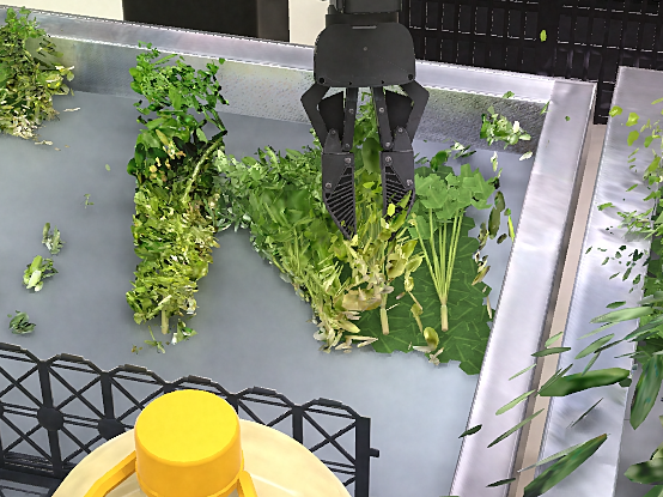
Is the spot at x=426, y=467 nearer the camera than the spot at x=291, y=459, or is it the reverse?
the spot at x=291, y=459
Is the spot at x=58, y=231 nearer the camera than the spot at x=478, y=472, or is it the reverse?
the spot at x=478, y=472
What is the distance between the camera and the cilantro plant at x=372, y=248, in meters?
around 1.29 meters
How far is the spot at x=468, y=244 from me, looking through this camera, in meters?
around 1.37 meters
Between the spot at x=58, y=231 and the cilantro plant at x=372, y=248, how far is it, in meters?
around 0.27 meters
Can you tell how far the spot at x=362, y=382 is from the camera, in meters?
around 1.25 meters
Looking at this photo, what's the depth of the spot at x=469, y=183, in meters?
around 1.42 meters
